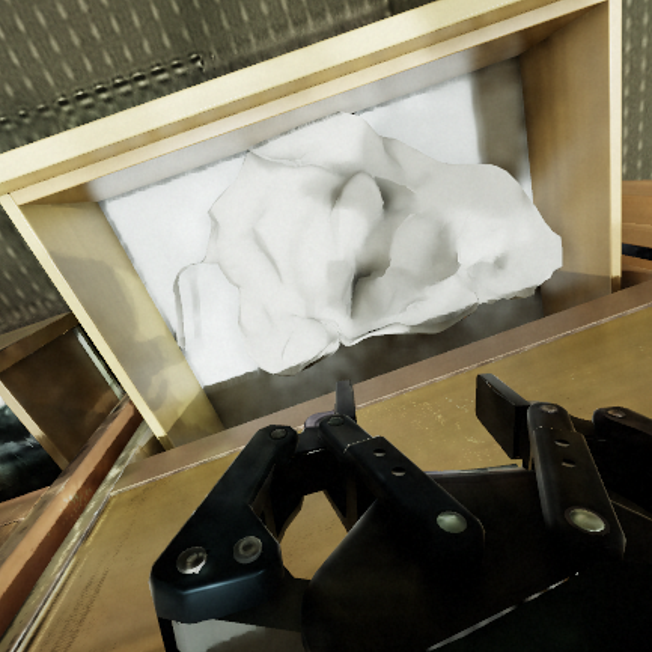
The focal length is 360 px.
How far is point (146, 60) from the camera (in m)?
0.447
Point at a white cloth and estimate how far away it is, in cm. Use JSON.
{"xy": [374, 217], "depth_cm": 43.4}
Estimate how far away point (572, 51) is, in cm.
37.4
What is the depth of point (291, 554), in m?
0.228
